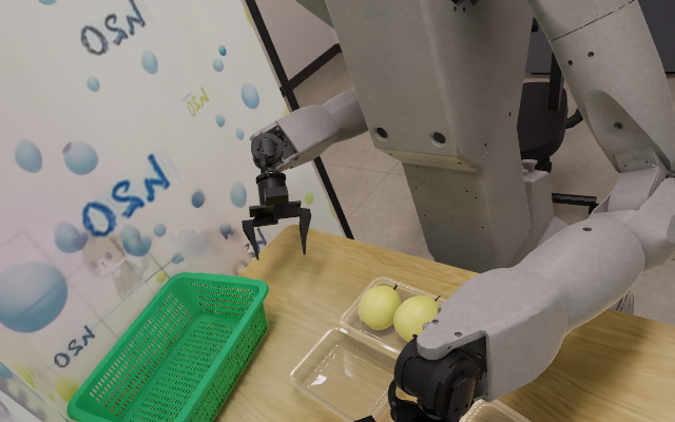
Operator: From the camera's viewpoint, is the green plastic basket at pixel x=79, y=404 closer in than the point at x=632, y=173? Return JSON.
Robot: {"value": false}
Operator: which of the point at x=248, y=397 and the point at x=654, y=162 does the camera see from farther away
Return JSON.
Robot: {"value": "point at x=248, y=397"}
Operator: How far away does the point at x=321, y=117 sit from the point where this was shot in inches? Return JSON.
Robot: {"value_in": 43.4}
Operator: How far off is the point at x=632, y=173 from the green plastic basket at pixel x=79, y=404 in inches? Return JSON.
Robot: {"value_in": 38.6}
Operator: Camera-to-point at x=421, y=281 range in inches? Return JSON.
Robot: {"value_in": 39.9}
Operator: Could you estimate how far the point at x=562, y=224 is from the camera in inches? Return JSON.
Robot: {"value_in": 54.7}
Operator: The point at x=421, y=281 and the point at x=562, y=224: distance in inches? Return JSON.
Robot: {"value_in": 23.2}
